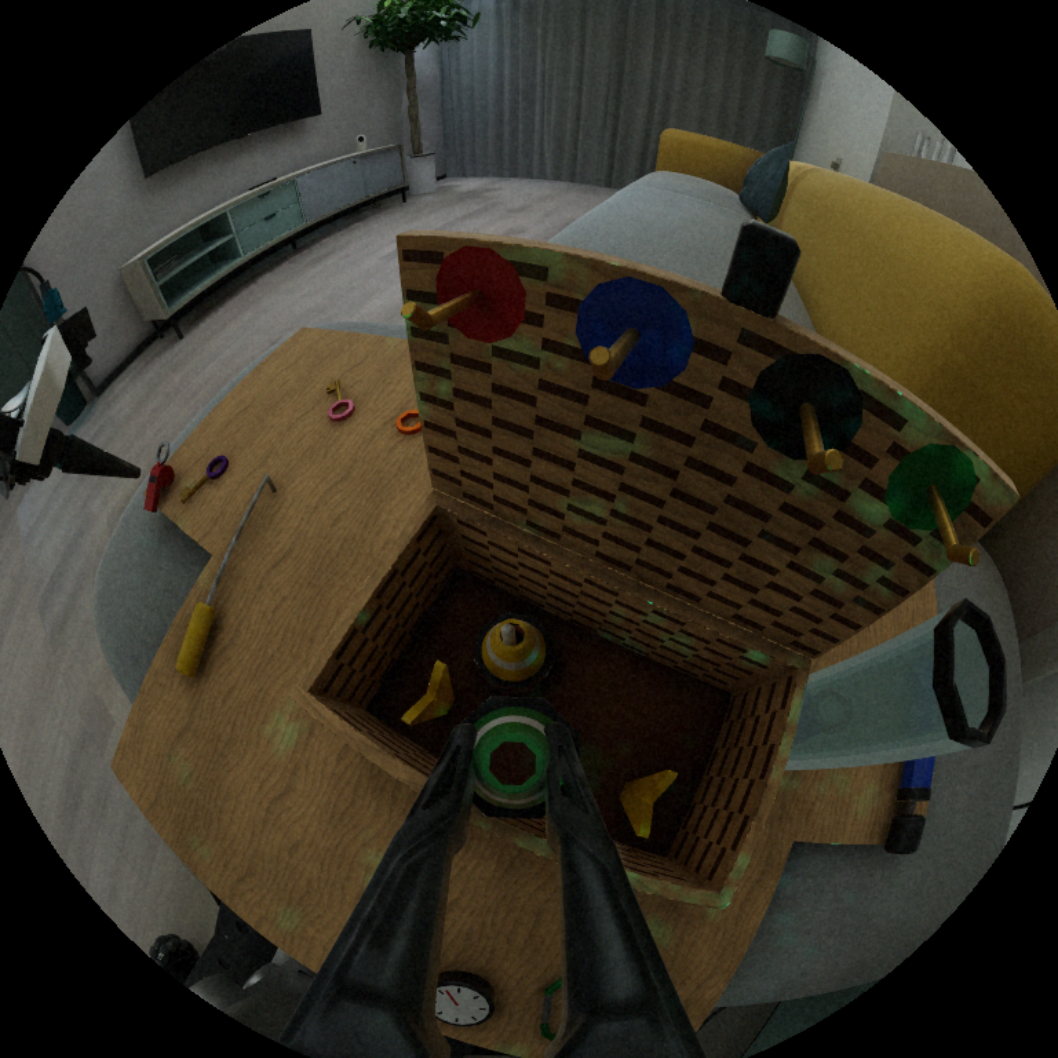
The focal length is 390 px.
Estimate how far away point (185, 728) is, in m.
0.149
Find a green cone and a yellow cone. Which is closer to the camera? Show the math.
Green cone: pixel (515, 725), depth ≈ 7.7 cm
Yellow cone: pixel (506, 668), depth ≈ 15.0 cm
Comparison: 7.7 < 15.0
Answer: green cone
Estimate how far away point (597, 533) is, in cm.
13.1
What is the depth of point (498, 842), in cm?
13.8
